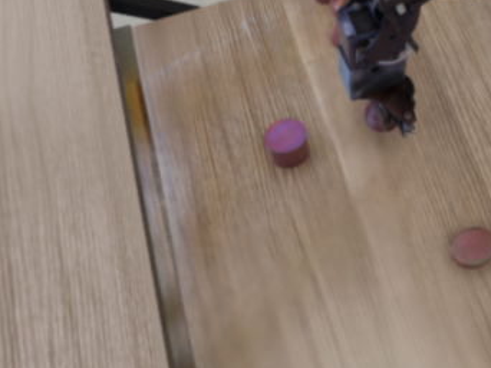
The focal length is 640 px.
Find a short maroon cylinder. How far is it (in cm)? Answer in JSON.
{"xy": [468, 247], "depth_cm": 57.3}
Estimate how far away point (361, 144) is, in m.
0.64
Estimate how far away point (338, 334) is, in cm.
56.4
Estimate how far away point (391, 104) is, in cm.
51.3
